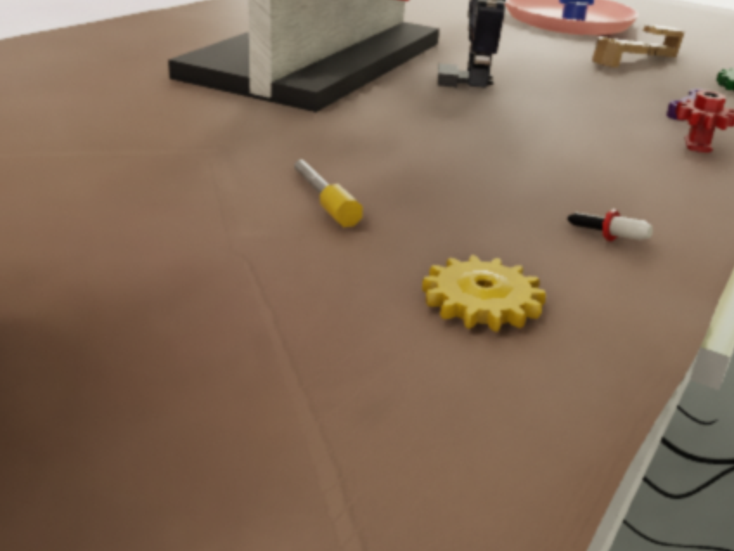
Operator: How far into the scene is the yellow gear at (492, 295), counting from the camera?
Robot: about 49.5 centimetres
Operator: If I'm looking through this camera, how far away is the board at (369, 37)?
Robot: about 98.0 centimetres
Operator: If you measured straight from the yellow gear at (492, 295) to pixel (7, 137) with a ruler, what would you get?
Robot: about 44.1 centimetres
Operator: What's the range from the camera to pixel (430, 435)?
Robot: about 40.4 centimetres
Operator: So how far away from us is the red gear at (707, 101) in this picture?
Robot: about 74.9 centimetres
Operator: Depth to the pink plate at (544, 4), please.
Robot: about 128.1 centimetres
Operator: Could you tell me how far apart the board at (369, 37) and pixel (506, 146) really are?
Robot: about 30.6 centimetres
Operator: What's the range from the camera to pixel (360, 220)?
Robot: about 60.3 centimetres
